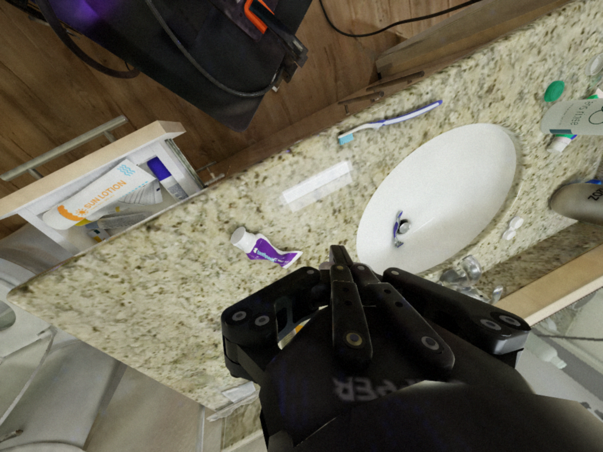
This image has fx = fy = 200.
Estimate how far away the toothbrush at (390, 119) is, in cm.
32.1
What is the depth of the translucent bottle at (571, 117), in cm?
35.3
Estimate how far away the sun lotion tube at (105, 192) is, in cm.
30.4
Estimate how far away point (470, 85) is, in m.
0.332
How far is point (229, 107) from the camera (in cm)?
35.9
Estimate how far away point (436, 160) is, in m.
0.523
